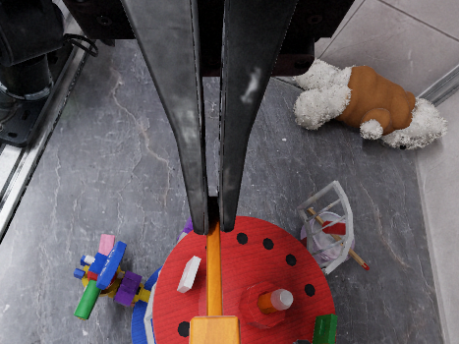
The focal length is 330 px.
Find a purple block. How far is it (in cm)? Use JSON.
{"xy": [129, 281], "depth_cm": 32.9}
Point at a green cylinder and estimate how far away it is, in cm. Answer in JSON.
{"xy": [86, 309], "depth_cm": 29.3}
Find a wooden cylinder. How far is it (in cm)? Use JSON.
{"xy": [270, 303], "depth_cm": 23.0}
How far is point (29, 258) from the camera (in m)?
0.402
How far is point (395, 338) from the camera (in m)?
0.538
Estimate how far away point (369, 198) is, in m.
0.646
